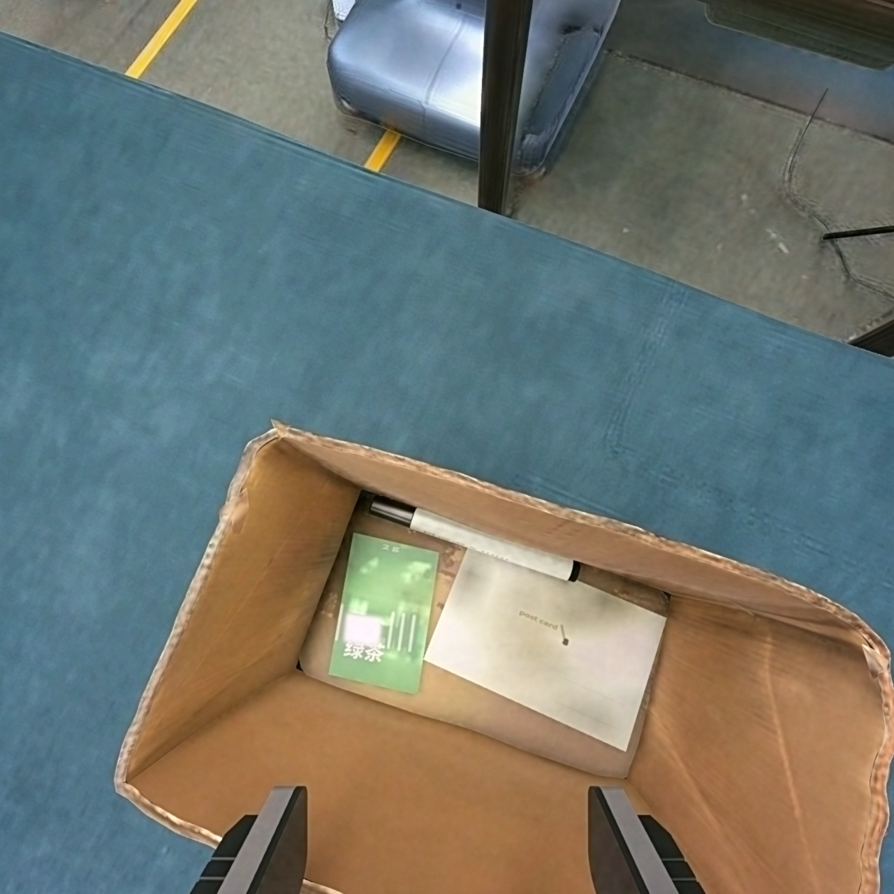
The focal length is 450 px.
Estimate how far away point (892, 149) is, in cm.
121.0
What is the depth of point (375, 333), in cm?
34.9
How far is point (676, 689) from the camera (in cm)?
25.6
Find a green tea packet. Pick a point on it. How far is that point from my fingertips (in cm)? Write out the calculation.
Where the fingertips would meet: at (447, 825), depth ~ 10.4 cm
Green tea packet: at (367, 632), depth ~ 29.7 cm
Ahead = object depth - fingertip depth = 29.7 - 10.4 = 19.3 cm
Right of the fingertips ~ -5.2 cm
Down from the fingertips ~ 3.4 cm
Distance = sqrt(ahead**2 + right**2 + down**2) = sqrt(19.3**2 + (-5.2)**2 + 3.4**2) = 20.3 cm
